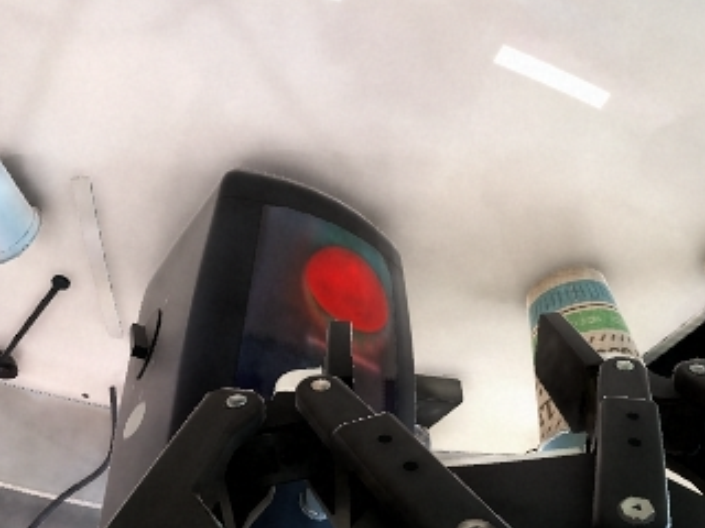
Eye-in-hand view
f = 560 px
The distance between the lens and point 505,311 is 39.6 centimeters.
The camera is separated from point 503,463 by 9.6 centimeters.
In this image, the depth of point 16,104 is roughly 23.8 centimeters.
Seen from the camera, the long thin whitish strip at pixel 100,276 lies at a depth of 34.7 centimeters.
The camera sees point 521,496 at a depth of 8.5 centimeters.
Seen from the camera, point 360,25 lies at a depth of 21.9 centimeters.
Measured point to point, point 635,309 and the long thin whitish strip at pixel 100,276 are 39.9 centimeters apart.
In camera coordinates, point 128,34 has a depth of 21.5 centimeters.
